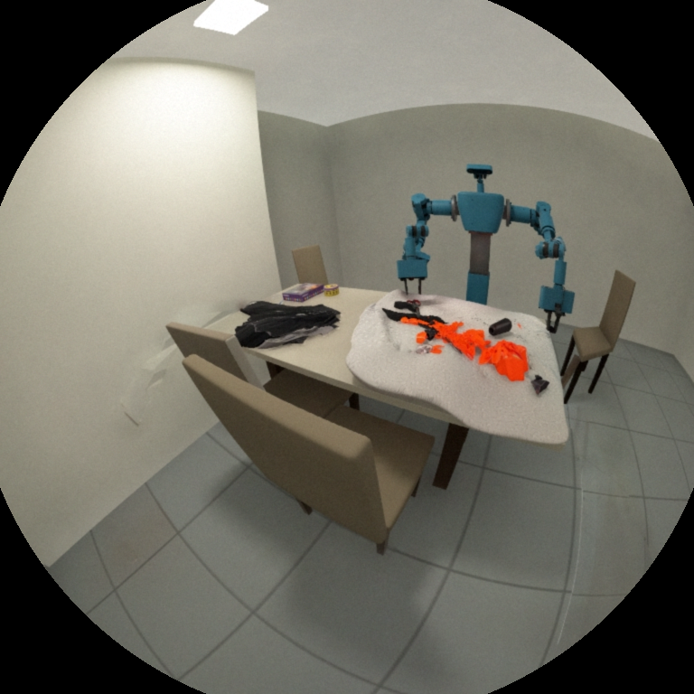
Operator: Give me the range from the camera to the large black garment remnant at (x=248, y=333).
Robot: That's 1.074 m.
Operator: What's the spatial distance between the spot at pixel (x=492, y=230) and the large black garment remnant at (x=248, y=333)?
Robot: I get 1.418 m.
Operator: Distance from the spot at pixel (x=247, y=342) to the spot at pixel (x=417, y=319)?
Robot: They're about 0.737 m apart.
